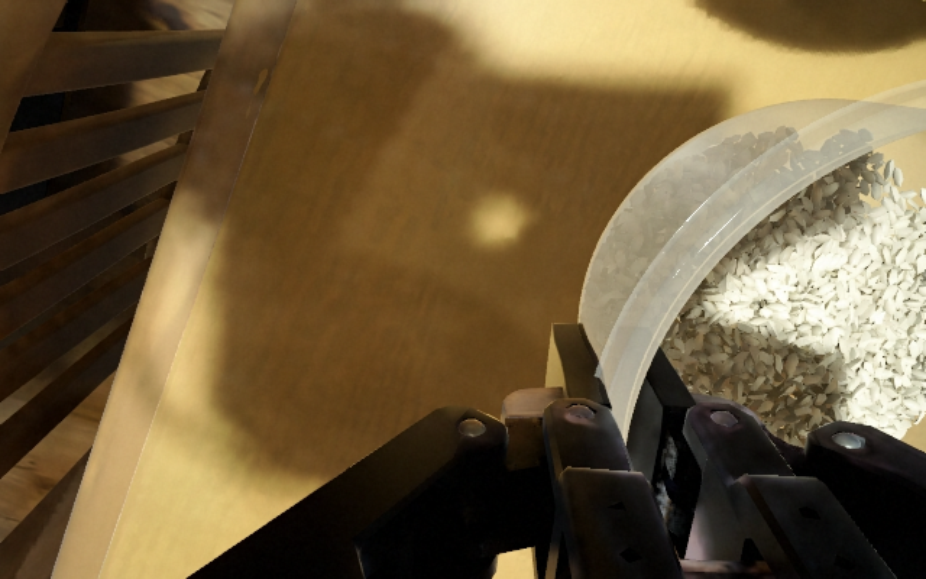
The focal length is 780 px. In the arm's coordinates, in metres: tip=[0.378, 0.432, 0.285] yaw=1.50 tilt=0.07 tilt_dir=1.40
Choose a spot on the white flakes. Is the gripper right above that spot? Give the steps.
White flakes: pixel (894, 365)
Where the gripper would land: (487, 162)
Gap right in the picture ~ 0.096 m
Gap up in the picture ~ -0.015 m
Picture right, in the arm's axes = (cos(yaw), sin(yaw)) = (cos(1.50), sin(1.50)) = (0.071, 0.997)
Picture up, in the arm's axes = (-sin(yaw), cos(yaw)) = (-0.997, 0.071)
Move = gap right * picture right + gap up * picture up = 0.096 * (0.071, 0.997) + (-0.015) * (-0.997, 0.071) = (0.022, 0.095) m
New position = tip + move = (0.378, 0.432) + (0.022, 0.095) = (0.400, 0.527) m
Distance to move = sqrt(0.022**2 + 0.095**2) = 0.098 m
Lined up (within 0.02 m)? 0.098 >= 0.02, so no
